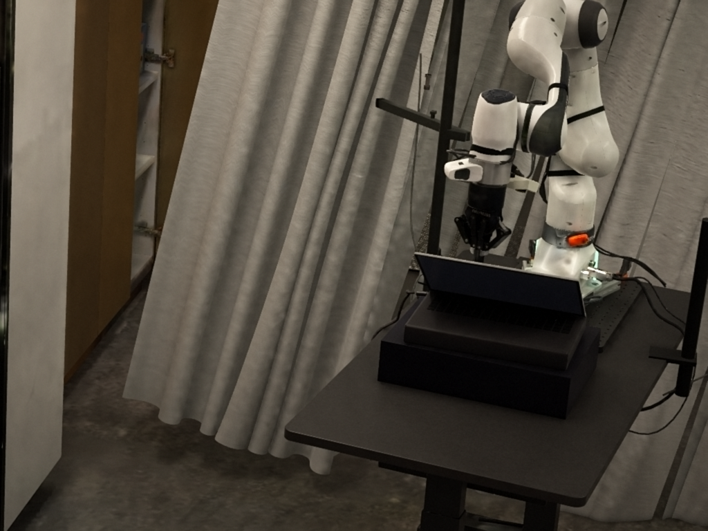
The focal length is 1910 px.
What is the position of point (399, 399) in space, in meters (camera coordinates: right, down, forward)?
(0.093, 0.273, 3.867)

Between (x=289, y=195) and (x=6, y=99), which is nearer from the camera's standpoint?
(x=6, y=99)

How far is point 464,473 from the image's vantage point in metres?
3.584

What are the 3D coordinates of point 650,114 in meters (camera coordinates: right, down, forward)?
(0.753, -0.383, 4.837)

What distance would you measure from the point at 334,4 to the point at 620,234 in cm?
95.1

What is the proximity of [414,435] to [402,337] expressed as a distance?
0.290m

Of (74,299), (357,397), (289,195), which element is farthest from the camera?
(74,299)

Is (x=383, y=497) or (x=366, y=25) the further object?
(x=383, y=497)

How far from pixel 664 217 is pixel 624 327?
2.190ft

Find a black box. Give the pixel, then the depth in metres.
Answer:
(511, 388), 3.854 metres

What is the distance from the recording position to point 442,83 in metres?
4.899

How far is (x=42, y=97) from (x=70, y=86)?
0.684 ft

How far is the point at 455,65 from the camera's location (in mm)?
4222

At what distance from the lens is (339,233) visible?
4962 mm

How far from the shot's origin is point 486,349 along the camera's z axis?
12.671 feet

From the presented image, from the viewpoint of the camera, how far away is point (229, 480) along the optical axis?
5196 millimetres

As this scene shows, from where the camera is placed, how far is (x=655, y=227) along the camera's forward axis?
4940mm

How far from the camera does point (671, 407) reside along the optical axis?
504.9 cm

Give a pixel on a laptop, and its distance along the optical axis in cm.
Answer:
[448, 315], 395.9 cm

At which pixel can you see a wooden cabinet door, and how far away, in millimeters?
(117,52), 5524 millimeters
